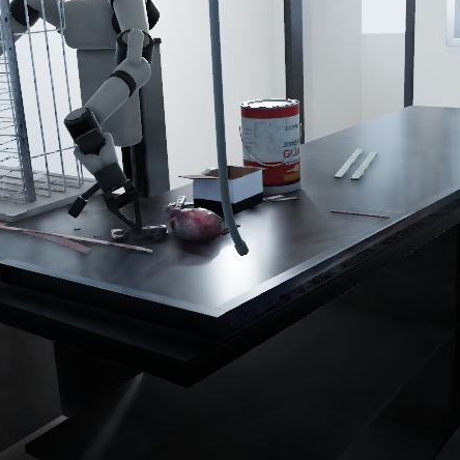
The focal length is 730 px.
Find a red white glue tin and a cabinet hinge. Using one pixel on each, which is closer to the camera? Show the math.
Red white glue tin: at (281, 124), depth ≈ 172.4 cm
Cabinet hinge: at (144, 231), depth ≈ 150.0 cm
Comparison: 150.0 < 172.4
Closer to the camera: cabinet hinge
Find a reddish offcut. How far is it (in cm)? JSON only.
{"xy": [70, 246], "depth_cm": 146.9}
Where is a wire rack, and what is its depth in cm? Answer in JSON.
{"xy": [55, 190], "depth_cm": 184.0}
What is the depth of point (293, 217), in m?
1.590
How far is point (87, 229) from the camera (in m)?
1.580
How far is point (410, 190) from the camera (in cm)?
175.3
